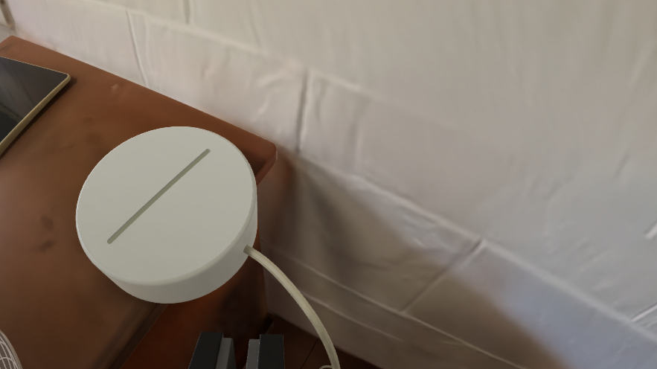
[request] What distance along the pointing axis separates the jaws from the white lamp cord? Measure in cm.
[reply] 6.4
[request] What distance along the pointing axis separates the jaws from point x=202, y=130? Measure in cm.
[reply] 13.6
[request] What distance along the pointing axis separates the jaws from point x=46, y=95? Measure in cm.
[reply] 21.4
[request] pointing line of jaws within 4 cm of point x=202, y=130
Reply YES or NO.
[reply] NO
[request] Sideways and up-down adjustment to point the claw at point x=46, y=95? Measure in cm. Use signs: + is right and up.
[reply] [-20.7, 7.5]
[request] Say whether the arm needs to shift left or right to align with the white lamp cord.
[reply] right
